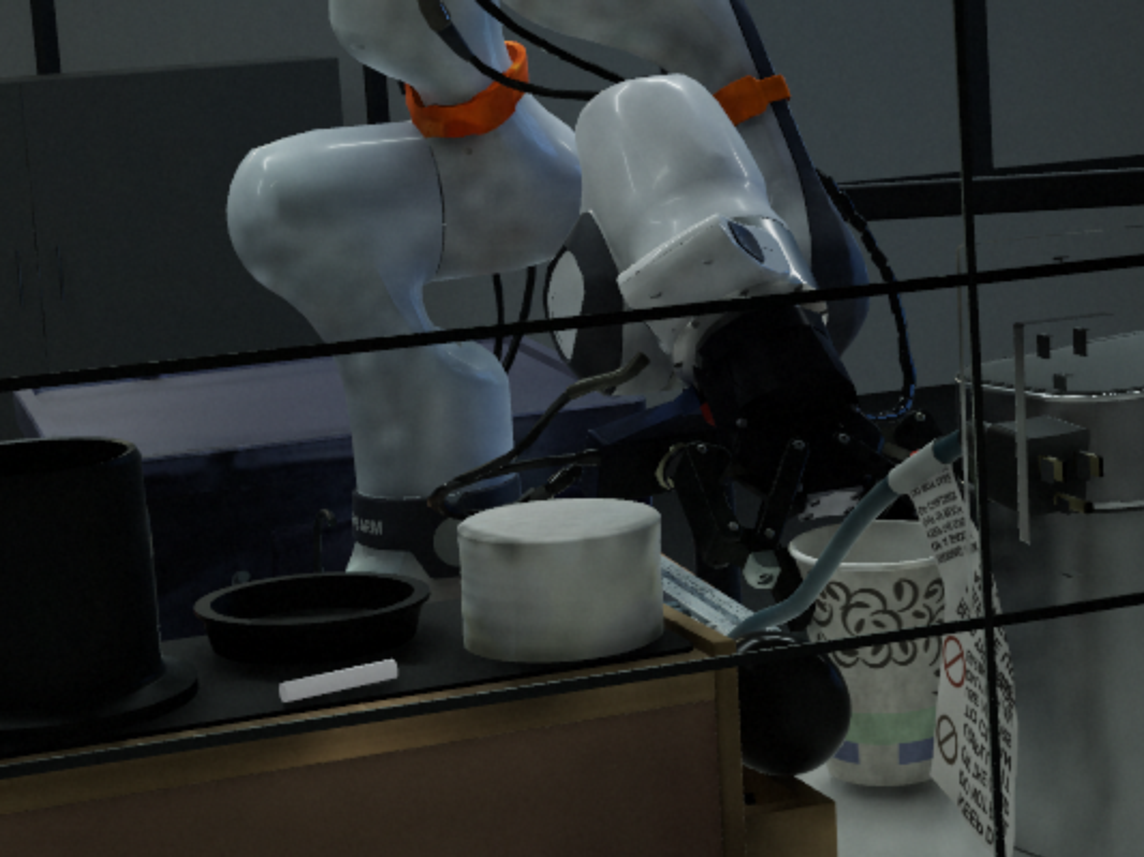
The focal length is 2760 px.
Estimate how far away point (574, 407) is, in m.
2.116
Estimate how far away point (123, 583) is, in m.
0.795
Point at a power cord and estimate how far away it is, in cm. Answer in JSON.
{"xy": [900, 477], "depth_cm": 94.6}
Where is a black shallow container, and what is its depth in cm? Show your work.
Location: (310, 628)
Edge pixels: (204, 626), (420, 610)
Span in pixels = √((420 − 204)² + (626 − 610)²) = 217 px
Physical span ≈ 6.7 cm
Depth = focal length × physical span ÷ span in pixels = 2760 × 6.7 ÷ 217 = 85.2 cm
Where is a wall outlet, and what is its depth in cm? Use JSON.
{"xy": [1022, 458], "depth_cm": 83.2}
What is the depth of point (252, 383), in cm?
235.7
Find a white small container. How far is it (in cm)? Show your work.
Location: (580, 555)
Edge pixels: (461, 583), (660, 577)
Span in pixels = √((660 − 461)² + (583 − 577)²) = 199 px
Physical span ≈ 6.1 cm
Depth = focal length × physical span ÷ span in pixels = 2760 × 6.1 ÷ 199 = 84.6 cm
